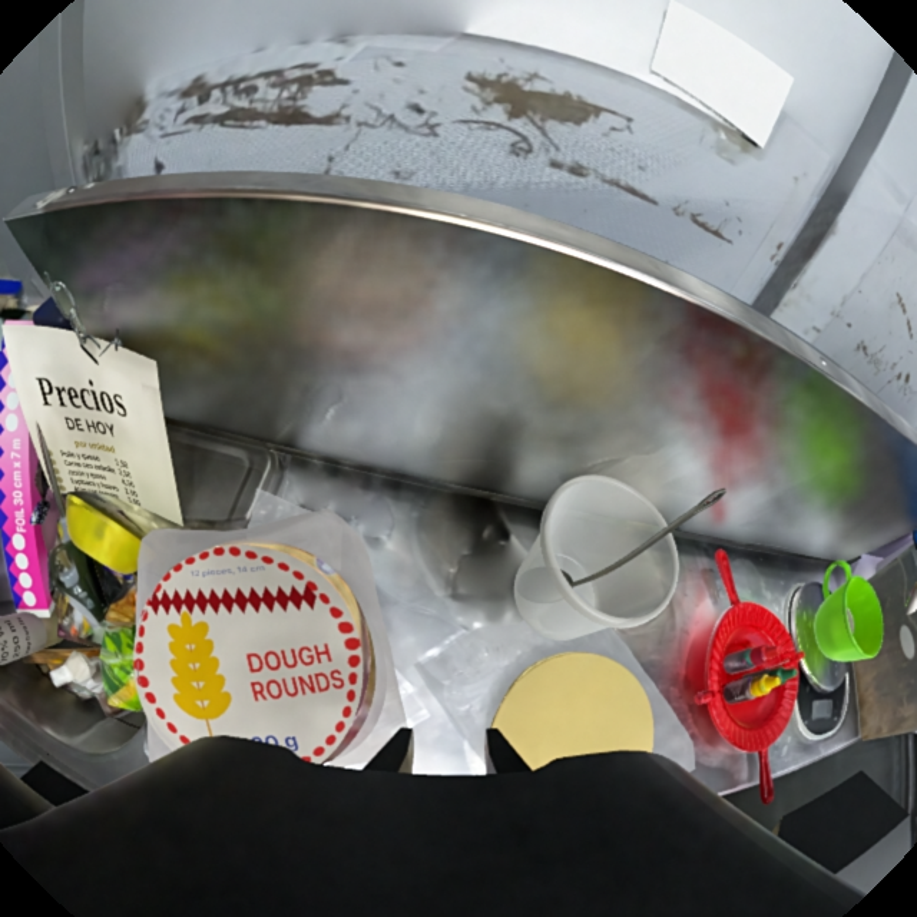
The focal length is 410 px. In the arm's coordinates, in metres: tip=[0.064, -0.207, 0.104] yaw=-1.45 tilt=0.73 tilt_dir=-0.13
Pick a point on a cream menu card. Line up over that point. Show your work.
Cream menu card: at (109, 411)
Spot straight below the gripper: (405, 726)
Gap right in the picture ~ -0.273 m
Gap up in the picture ~ 0.190 m
Picture right, in the arm's axes = (cos(yaw), sin(yaw)) = (cos(-1.45), sin(-1.45)) = (0.121, -0.993)
Picture up, in the arm's axes = (-sin(yaw), cos(yaw)) = (0.993, 0.121)
Move = gap right * picture right + gap up * picture up = -0.273 * (0.121, -0.993) + 0.190 * (0.993, 0.121) = (0.156, 0.294) m
Target = tip + move = (0.064, -0.207) + (0.156, 0.294) = (0.220, 0.087) m
Length of the move = sqrt(0.156**2 + 0.294**2) = 0.333 m
Lined up to begin with (within 0.02 m)? 0.333 >= 0.02, so no
